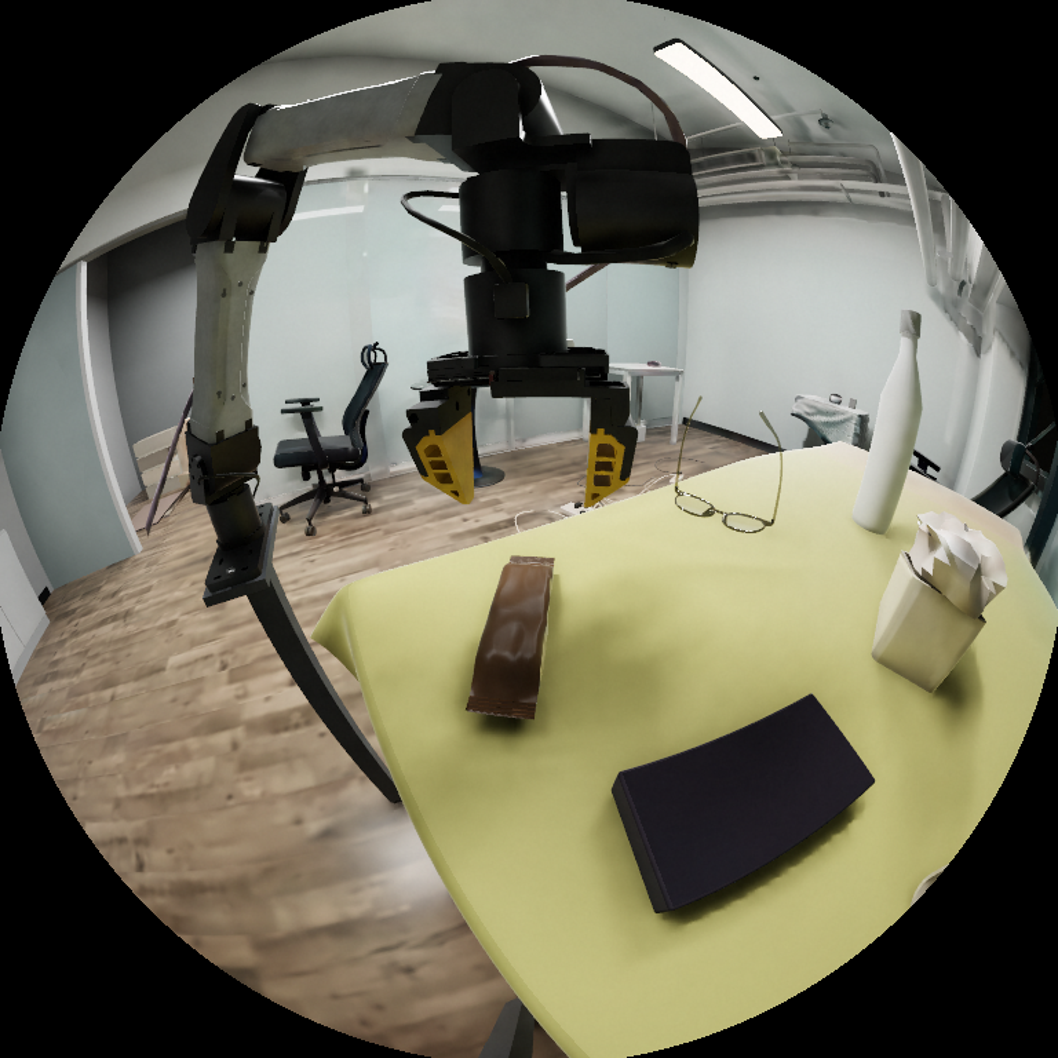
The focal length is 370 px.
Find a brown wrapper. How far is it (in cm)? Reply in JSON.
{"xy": [499, 674], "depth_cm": 21.4}
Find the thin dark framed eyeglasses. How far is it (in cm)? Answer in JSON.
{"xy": [700, 506], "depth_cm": 45.4}
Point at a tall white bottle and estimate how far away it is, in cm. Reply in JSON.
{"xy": [883, 491], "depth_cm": 35.5}
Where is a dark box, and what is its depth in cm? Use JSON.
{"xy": [677, 846], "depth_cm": 11.1}
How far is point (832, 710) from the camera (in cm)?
17.9
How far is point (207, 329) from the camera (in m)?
0.208
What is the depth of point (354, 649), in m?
0.262
